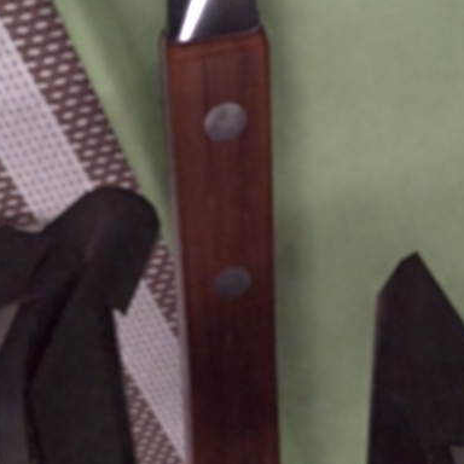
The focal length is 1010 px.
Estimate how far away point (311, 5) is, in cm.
13.3
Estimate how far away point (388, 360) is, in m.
0.111
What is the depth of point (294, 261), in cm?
16.3
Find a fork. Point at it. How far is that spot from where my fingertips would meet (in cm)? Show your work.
Where the fingertips would meet: pixel (261, 312), depth ≈ 13.0 cm
Fork: pixel (201, 22), depth ≈ 12.1 cm
Ahead = object depth − fingertip depth = 12.1 − 13.0 = -0.9 cm
Right of the fingertips ≈ -0.8 cm
Down from the fingertips ≈ -3.6 cm
Total distance = √(ahead² + right² + down²) = √((-0.9)² + (-0.8)² + (-3.6)²) = 3.8 cm
